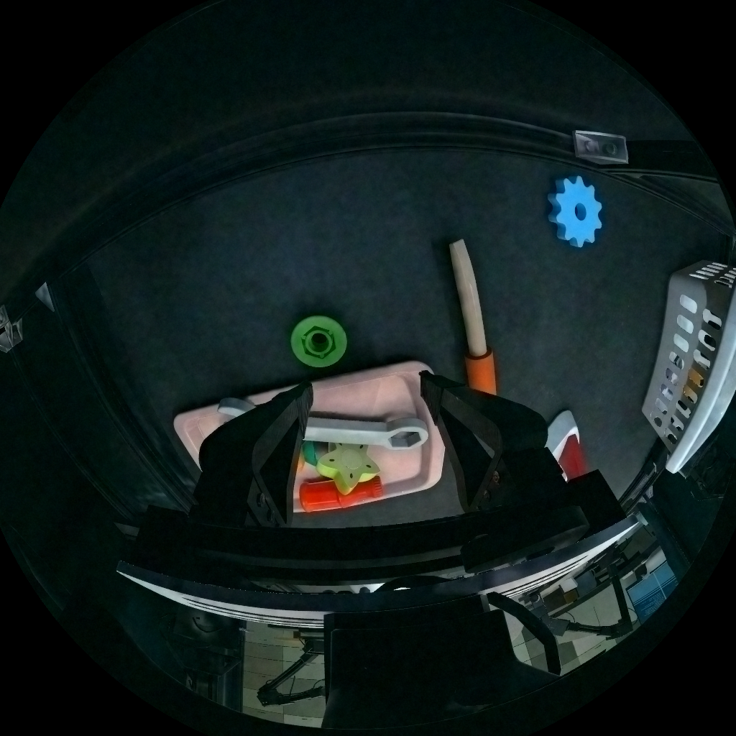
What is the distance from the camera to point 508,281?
16.8 centimetres

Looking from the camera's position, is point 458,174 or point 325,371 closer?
point 458,174

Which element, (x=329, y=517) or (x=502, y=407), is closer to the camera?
(x=502, y=407)

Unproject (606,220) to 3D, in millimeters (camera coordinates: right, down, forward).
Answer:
(196, -121, 143)

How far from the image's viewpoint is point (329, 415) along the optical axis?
0.678 feet

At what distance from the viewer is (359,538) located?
0.195 feet

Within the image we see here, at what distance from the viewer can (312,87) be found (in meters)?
0.069

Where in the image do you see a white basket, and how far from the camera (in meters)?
(675, 320), 0.171 meters

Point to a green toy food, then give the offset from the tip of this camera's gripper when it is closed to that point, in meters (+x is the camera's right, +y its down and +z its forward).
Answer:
(351, 463), offset (-0.011, 0.065, 0.046)

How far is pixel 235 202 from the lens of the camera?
0.129 m

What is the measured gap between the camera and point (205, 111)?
61 mm

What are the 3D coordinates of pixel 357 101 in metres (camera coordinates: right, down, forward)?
(-0.005, -0.138, 0.096)

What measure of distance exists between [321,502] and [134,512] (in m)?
0.347

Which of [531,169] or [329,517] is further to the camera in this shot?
[329,517]

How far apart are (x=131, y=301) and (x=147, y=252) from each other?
0.041 m

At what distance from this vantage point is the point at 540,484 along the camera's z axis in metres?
0.068

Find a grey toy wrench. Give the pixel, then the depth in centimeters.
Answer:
(351, 434), 19.8 centimeters

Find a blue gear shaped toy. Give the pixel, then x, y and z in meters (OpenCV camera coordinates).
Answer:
(577, 225), at (0.148, -0.101, 0.138)

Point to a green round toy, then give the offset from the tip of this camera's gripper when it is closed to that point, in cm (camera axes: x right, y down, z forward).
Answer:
[306,350], offset (-3.8, -1.8, 1.8)

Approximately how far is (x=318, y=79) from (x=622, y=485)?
810mm

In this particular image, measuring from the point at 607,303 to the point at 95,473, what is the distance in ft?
2.090

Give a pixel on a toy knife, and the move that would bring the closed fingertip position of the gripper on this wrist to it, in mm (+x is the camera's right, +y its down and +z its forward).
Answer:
[482, 359], offset (77, -12, 21)

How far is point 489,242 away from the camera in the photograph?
154mm
